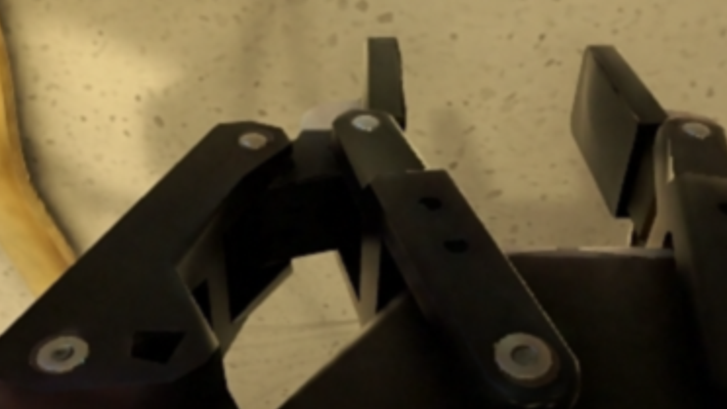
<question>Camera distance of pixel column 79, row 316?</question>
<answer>Approximately 8.3 cm</answer>
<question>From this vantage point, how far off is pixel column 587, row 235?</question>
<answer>Approximately 27.0 cm</answer>
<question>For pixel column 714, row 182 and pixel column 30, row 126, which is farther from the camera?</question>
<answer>Pixel column 30, row 126</answer>
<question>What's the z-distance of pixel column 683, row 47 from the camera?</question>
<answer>Approximately 22.9 cm</answer>
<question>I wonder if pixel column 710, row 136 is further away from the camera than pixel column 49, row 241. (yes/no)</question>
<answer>No</answer>
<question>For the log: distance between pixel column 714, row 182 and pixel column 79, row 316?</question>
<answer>Approximately 8.5 cm</answer>
